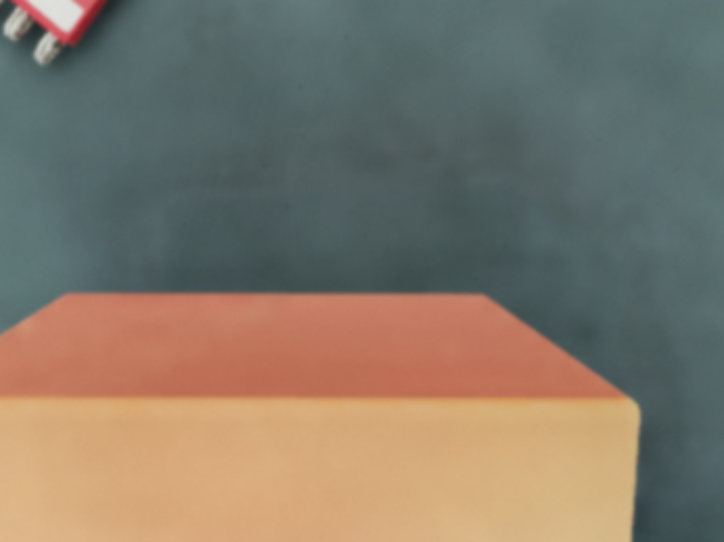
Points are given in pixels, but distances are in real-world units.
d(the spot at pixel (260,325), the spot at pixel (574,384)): 4.5 cm
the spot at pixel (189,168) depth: 21.6 cm
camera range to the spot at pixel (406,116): 21.8 cm
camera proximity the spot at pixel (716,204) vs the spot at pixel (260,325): the spot at pixel (260,325)
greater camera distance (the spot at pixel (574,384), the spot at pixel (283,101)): the spot at pixel (283,101)
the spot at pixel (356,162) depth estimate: 21.8 cm
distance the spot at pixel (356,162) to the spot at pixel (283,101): 2.1 cm
